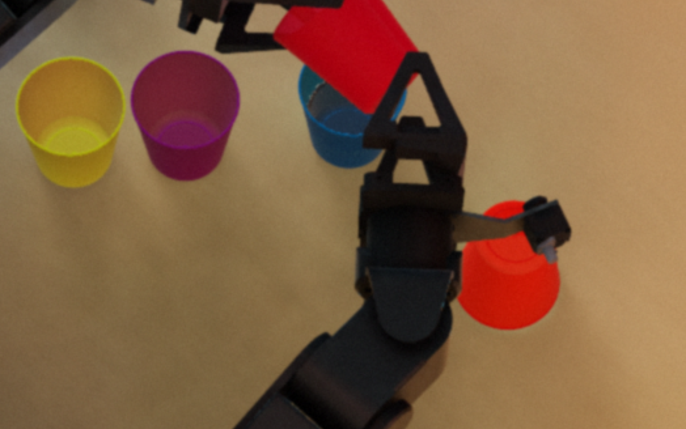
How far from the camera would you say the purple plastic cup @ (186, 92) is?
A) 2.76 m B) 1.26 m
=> A
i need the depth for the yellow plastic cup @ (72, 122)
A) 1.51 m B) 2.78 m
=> B
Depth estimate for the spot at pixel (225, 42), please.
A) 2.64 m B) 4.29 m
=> A
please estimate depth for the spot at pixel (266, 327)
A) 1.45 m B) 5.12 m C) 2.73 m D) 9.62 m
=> C
